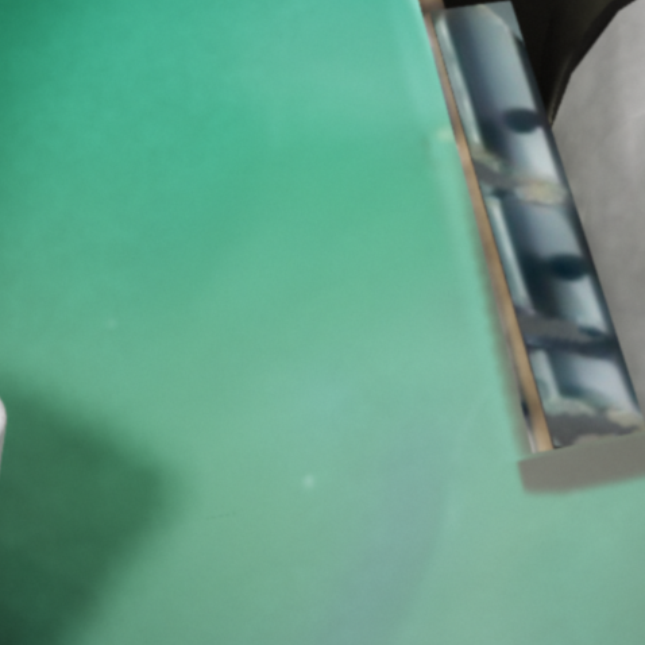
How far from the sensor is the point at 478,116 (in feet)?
1.591

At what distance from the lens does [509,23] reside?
0.497 meters

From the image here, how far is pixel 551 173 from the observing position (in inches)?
18.90

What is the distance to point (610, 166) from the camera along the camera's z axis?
565 mm

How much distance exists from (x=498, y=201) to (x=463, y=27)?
0.044 metres

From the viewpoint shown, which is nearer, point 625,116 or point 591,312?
point 591,312

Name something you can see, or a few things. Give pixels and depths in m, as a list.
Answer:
- long narrow strip [559, 344]: 0.461 m

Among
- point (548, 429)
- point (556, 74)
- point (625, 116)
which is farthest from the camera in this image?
point (556, 74)

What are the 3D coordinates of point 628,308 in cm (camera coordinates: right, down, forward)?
(7.7, -0.4, 58.0)

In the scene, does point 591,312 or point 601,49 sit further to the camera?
point 601,49

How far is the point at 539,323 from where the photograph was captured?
0.462 m

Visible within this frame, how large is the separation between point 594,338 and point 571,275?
0.015 m

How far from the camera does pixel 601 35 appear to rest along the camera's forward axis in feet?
1.907

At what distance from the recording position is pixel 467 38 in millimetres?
494

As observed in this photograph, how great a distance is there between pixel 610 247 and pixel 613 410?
0.413ft

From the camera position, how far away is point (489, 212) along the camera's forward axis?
474 mm

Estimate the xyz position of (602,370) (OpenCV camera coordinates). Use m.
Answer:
(0.056, 0.010, 0.459)

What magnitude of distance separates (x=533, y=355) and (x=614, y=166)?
119 mm
